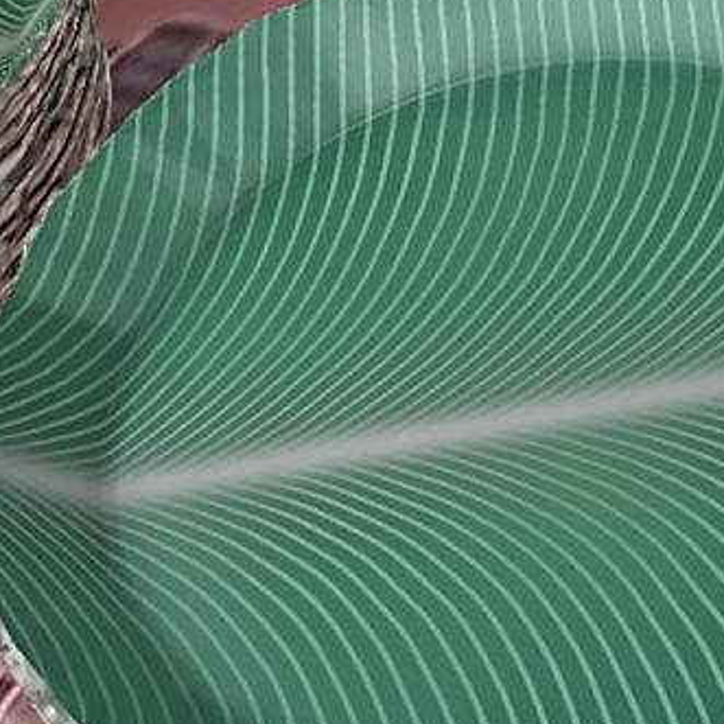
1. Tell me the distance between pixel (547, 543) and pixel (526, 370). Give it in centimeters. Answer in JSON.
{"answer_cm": 6.0}
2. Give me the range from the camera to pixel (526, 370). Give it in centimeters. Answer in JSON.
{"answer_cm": 79.4}
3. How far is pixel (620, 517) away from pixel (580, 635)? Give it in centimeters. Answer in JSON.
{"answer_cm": 3.8}
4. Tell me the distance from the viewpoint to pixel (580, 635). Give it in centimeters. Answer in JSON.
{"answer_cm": 73.3}
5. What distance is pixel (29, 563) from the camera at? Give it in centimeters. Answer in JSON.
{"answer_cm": 77.6}
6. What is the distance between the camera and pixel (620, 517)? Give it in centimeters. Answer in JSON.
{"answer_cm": 75.3}
